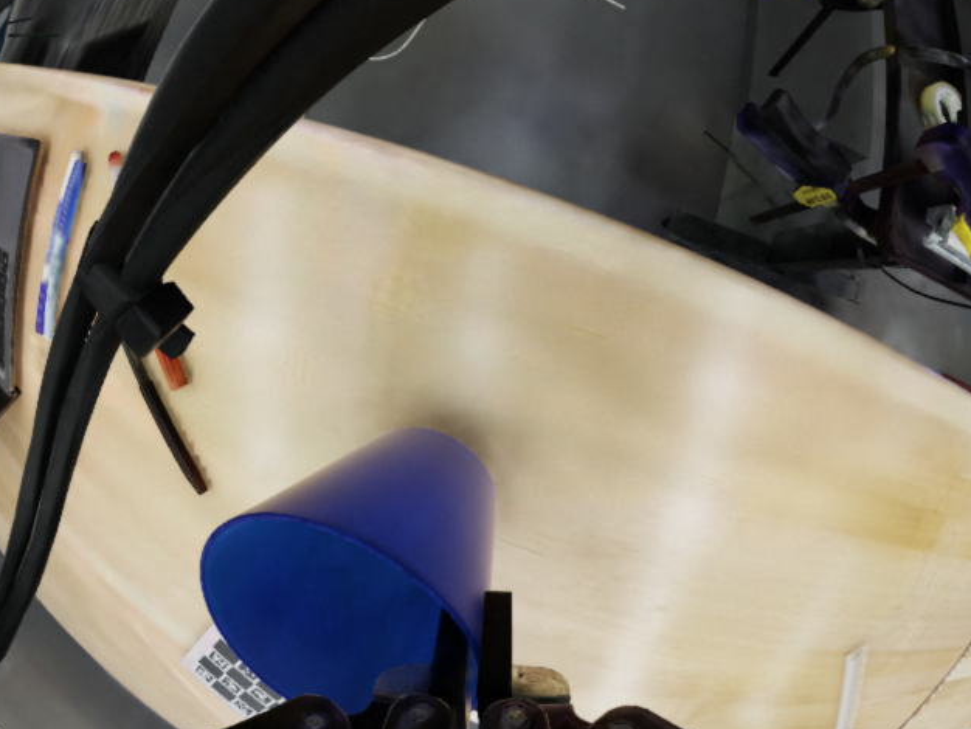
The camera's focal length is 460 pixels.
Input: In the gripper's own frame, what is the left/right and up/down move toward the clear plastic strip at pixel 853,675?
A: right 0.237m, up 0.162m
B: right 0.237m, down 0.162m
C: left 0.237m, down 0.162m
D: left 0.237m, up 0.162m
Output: B
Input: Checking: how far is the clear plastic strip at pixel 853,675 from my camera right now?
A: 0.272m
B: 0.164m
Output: B
